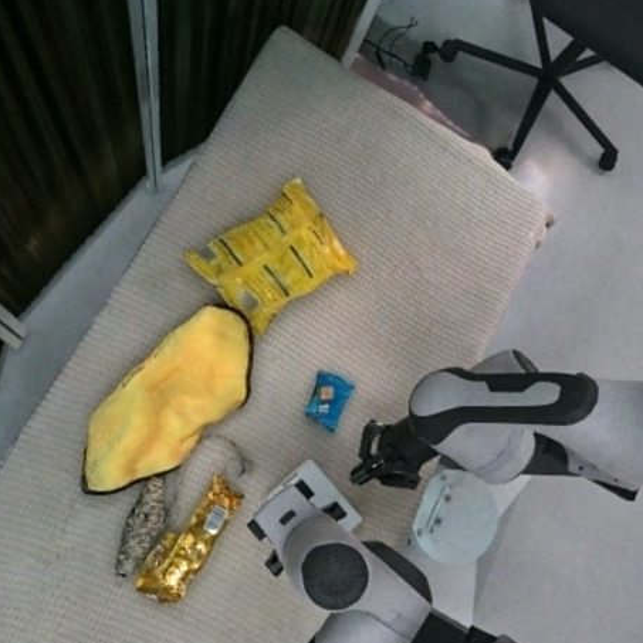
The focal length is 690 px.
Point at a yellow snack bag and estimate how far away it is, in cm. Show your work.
Pixel: (300, 253)
Opposite edges: (222, 295), (327, 223)
Size in pixels = sqrt((327 - 222)^2 + (295 - 223)^2) = 127 px
Real size ≈ 21.4 cm
Depth = focal length * real size / size in pixels = 690 * 21.4 / 127 = 116.3 cm
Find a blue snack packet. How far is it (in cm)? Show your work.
Pixel: (331, 393)
Opposite edges: (318, 420), (337, 376)
Size in pixels = sqrt((337 - 318)^2 + (420 - 376)^2) = 48 px
Real size ≈ 8.2 cm
Depth = focal length * real size / size in pixels = 690 * 8.2 / 48 = 117.9 cm
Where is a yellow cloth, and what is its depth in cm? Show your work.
Pixel: (161, 427)
Opposite edges: (131, 370), (198, 439)
Size in pixels = sqrt((198 - 131)^2 + (439 - 370)^2) = 96 px
Real size ≈ 14.8 cm
Depth = focal length * real size / size in pixels = 690 * 14.8 / 96 = 106.4 cm
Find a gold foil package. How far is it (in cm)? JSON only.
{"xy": [175, 571], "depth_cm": 99.6}
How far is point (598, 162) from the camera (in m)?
2.275
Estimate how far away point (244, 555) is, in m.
1.078
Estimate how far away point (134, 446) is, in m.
1.002
